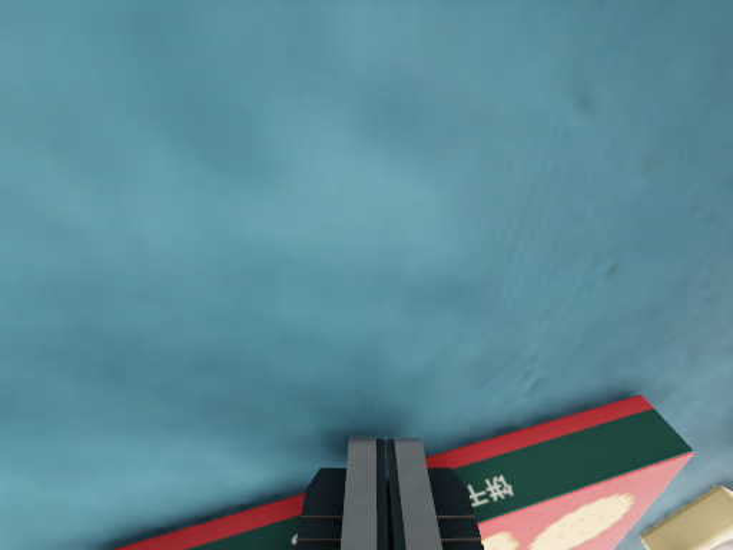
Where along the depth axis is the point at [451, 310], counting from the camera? 7.8 cm
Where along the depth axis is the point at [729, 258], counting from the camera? 9.4 cm
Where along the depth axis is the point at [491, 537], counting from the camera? 9.8 cm
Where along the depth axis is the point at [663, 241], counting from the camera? 8.4 cm
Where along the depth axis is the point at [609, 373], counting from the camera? 10.8 cm
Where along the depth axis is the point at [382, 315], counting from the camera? 7.4 cm
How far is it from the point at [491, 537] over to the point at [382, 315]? 6.1 cm
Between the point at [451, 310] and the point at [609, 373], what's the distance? 5.5 cm
